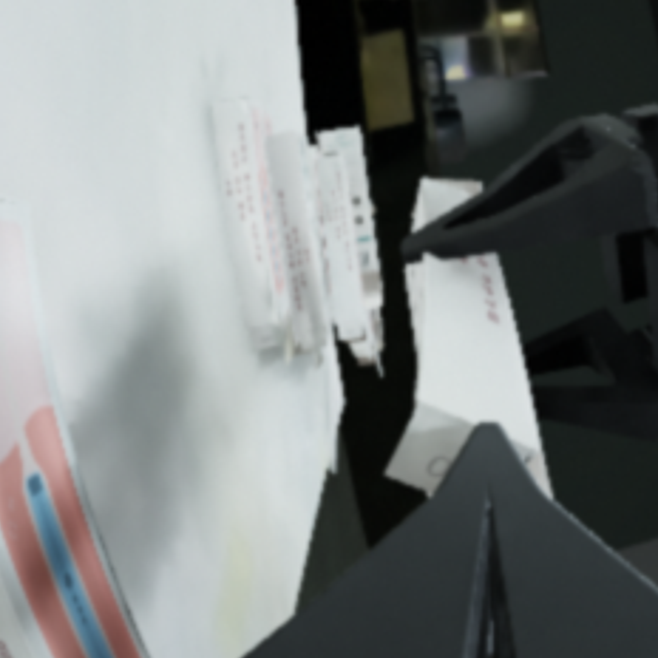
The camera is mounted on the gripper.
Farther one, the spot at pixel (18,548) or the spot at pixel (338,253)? The spot at pixel (338,253)
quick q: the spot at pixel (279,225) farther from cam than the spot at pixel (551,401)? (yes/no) Yes
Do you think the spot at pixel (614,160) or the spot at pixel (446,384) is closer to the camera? The spot at pixel (446,384)
